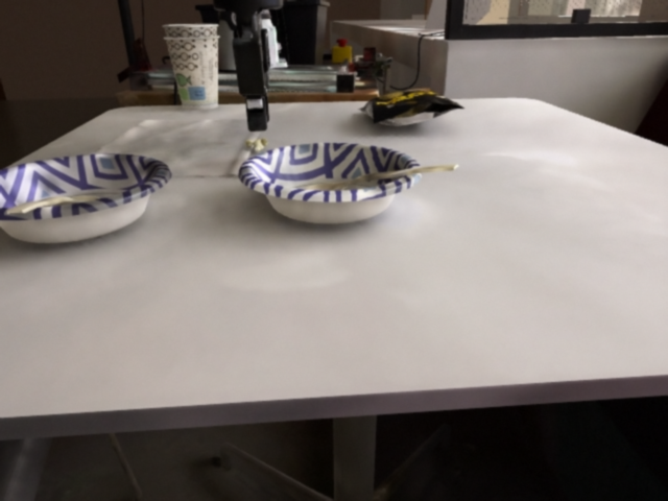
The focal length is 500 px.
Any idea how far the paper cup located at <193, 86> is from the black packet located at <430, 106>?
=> around 385 mm
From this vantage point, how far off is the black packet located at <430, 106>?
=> around 753 mm
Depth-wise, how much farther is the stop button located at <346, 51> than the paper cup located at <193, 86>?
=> around 989 mm
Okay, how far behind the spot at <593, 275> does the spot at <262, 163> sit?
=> around 119 mm
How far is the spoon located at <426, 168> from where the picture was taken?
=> around 366 mm
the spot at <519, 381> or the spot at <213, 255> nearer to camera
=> the spot at <519, 381>
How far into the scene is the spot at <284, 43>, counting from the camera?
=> around 1451 mm
